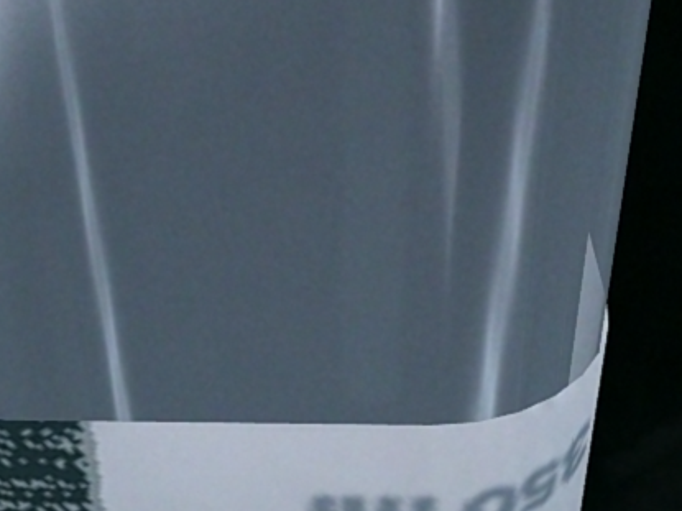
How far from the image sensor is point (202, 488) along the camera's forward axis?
83 millimetres

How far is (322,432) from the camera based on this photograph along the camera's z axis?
0.080 m

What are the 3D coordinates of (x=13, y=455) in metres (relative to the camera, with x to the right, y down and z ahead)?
(-0.021, 0.013, 0.081)

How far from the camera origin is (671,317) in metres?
0.141

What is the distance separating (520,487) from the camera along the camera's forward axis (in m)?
0.084

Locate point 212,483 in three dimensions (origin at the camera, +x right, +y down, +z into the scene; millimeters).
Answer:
(-8, 15, 82)

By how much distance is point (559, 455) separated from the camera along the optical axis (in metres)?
0.086

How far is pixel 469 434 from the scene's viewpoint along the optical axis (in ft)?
0.262

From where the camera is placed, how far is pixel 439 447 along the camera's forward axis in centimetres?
8.0

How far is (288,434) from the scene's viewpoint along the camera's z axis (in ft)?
0.261

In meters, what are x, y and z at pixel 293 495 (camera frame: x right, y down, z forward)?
(-0.003, 0.016, 0.083)

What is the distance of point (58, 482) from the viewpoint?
0.083 meters
